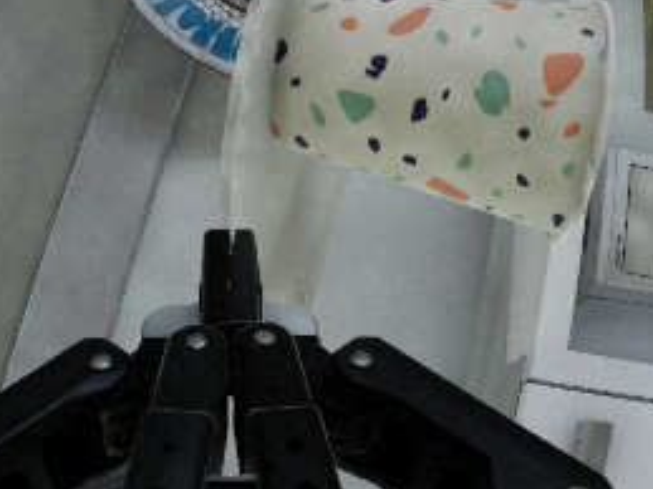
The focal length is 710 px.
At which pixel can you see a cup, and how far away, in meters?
[520, 134], 0.214 meters

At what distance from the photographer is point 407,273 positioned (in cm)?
77.4

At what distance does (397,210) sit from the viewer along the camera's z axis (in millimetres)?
794

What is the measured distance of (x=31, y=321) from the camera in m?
0.774

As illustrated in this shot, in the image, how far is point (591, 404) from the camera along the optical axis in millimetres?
364

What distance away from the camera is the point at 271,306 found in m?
0.150

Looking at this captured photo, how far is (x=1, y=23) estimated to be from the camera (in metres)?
0.610

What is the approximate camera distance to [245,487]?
0.109m

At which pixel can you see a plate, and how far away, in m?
(306, 187), 0.327 m

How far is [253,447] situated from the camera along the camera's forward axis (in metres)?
0.109
